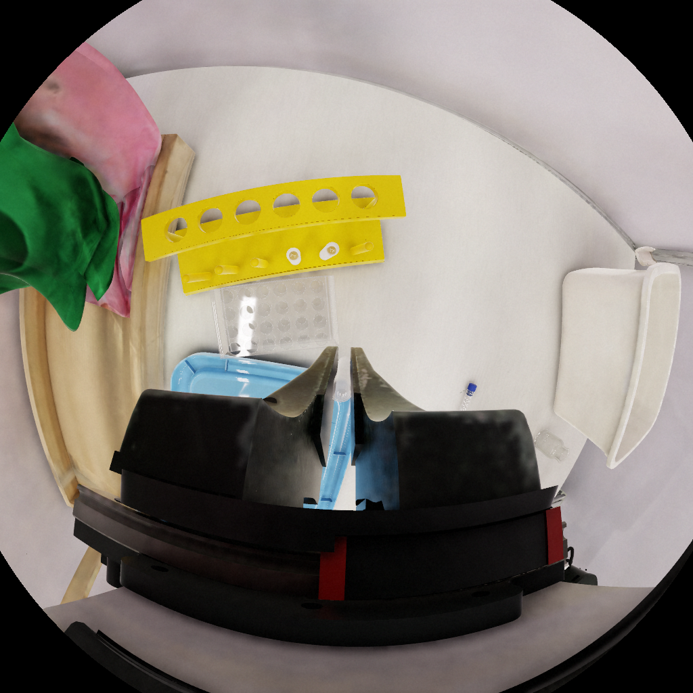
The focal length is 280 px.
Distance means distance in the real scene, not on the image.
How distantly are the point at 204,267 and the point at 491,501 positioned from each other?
1.036 ft

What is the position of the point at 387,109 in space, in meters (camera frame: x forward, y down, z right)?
(0.262, -0.305, 0.053)

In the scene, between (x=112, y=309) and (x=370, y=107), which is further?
(x=370, y=107)

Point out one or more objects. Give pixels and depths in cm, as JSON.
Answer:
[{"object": "white plastic bin", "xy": [600, 320], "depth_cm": 29.3}, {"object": "clear tray", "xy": [224, 323], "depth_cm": 27.1}, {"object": "yellow test tube rack", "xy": [306, 229], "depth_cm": 27.7}, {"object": "small clear glass flask", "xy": [552, 448], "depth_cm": 39.9}]

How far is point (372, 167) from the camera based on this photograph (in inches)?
11.12

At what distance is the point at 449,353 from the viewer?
36.2cm

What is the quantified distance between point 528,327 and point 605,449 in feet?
0.84

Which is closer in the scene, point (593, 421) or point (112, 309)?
point (112, 309)

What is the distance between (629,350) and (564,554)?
0.42 meters

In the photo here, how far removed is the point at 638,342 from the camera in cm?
21.6

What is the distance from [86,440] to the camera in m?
0.28

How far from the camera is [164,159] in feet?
0.62

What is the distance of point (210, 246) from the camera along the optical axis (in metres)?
0.26

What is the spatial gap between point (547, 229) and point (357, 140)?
327 mm

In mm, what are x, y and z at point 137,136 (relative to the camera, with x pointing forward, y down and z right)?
(133, -172, -171)

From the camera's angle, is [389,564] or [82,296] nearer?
[389,564]

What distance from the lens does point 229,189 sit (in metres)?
0.26

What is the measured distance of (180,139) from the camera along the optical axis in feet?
0.64
